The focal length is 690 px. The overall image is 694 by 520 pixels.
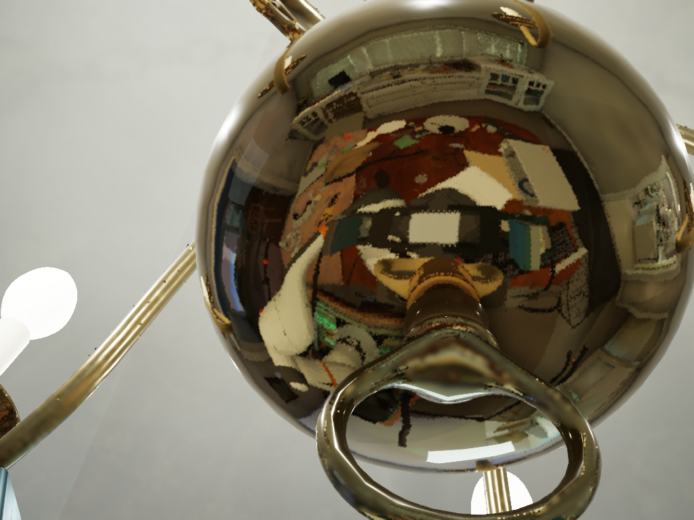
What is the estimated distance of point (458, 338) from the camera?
11.5cm

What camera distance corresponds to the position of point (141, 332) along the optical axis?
0.868 ft

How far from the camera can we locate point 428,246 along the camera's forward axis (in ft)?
0.43

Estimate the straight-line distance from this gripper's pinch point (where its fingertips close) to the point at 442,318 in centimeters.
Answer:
3.2

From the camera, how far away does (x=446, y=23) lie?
131mm

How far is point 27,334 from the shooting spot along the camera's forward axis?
39.9 cm

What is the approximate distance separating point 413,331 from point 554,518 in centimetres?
4.0

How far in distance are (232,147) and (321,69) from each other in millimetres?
25

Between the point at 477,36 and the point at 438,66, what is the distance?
1.0 cm

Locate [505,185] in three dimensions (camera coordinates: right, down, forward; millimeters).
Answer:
(29, -14, 127)

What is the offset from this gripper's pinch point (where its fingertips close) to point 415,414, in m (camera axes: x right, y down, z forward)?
(0.007, 0.007, 0.056)

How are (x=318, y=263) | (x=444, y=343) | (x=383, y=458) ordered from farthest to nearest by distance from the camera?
(x=383, y=458)
(x=318, y=263)
(x=444, y=343)

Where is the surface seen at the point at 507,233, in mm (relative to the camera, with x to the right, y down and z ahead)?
(30, -5, 129)

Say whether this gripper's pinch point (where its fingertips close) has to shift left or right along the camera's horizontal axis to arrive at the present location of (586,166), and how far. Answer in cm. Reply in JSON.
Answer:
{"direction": "right", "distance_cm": 3.7}

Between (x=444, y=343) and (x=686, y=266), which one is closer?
(x=444, y=343)

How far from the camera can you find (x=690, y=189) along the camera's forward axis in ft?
0.46

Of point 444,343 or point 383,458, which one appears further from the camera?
point 383,458

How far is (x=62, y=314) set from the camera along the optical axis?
42.7 centimetres

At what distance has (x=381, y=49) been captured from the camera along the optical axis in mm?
131

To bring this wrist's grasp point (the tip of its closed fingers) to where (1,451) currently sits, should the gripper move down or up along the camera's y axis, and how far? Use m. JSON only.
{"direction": "down", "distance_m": 0.036}

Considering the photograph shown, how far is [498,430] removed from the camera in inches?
5.82

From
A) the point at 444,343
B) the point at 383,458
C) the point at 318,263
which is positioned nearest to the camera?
the point at 444,343

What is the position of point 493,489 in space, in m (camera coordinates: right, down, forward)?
(0.056, 0.088, 0.265)

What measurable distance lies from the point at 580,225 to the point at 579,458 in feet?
0.16

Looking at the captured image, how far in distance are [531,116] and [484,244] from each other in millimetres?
25
